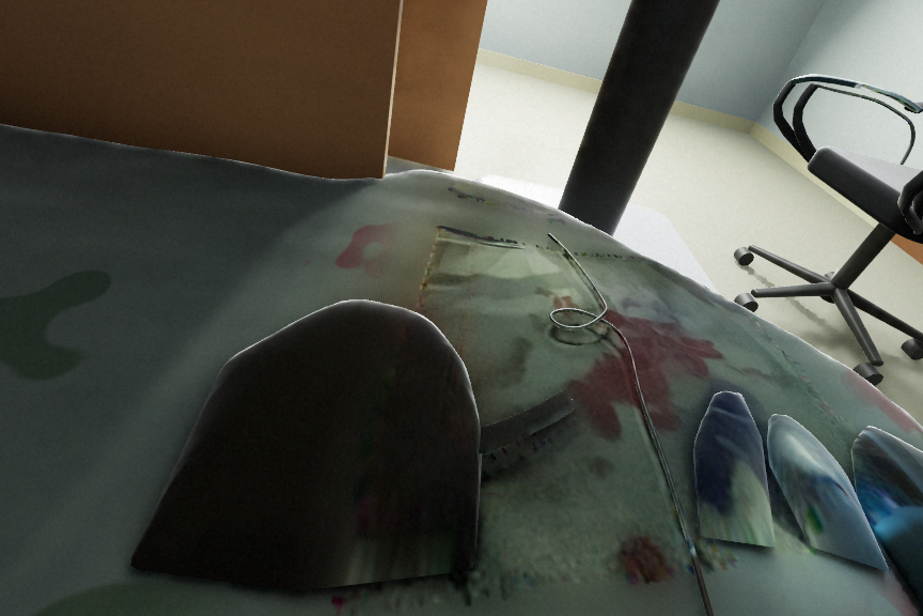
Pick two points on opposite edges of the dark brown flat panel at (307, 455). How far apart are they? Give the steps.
True size ≈ 17.5 cm
Edge pixels: (204, 404), (476, 540)
Size in pixels = √((476 - 204)² + (540 - 404)²) = 304 px
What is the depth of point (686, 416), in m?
0.391
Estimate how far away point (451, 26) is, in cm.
144.6
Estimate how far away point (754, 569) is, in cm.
29.7
